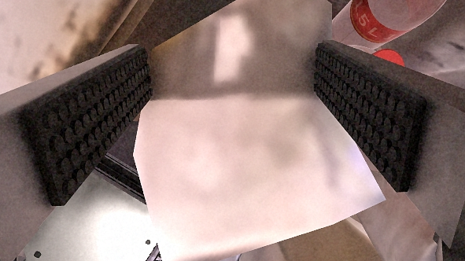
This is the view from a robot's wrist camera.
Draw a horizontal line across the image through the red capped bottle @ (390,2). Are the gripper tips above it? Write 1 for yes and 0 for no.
0
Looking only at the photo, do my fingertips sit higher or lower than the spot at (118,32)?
lower
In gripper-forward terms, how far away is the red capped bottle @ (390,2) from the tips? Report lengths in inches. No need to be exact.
10 in
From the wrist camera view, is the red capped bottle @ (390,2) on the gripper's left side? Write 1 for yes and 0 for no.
0
